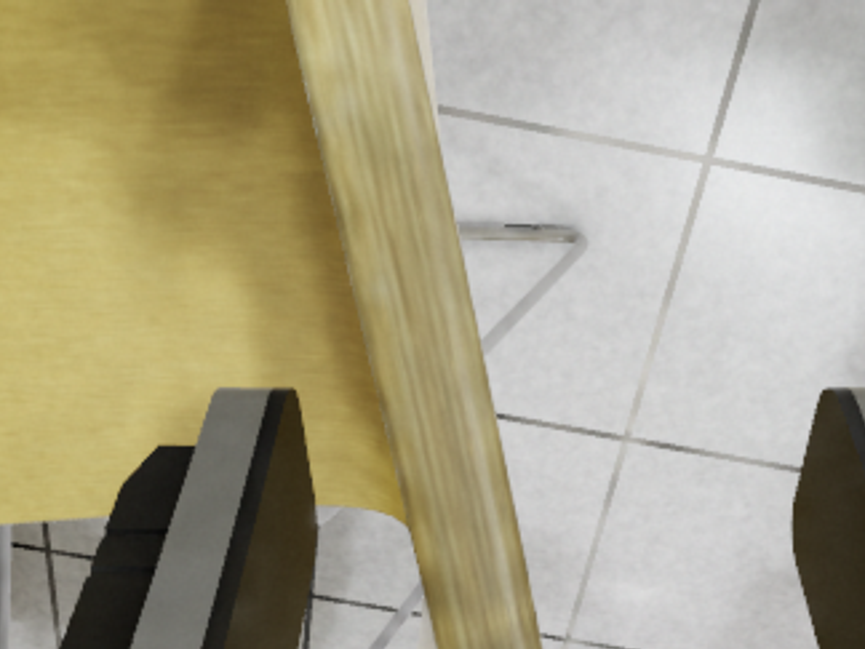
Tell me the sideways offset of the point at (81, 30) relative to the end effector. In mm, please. 179 left
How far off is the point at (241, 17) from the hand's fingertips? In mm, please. 409
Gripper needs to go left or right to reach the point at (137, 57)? left
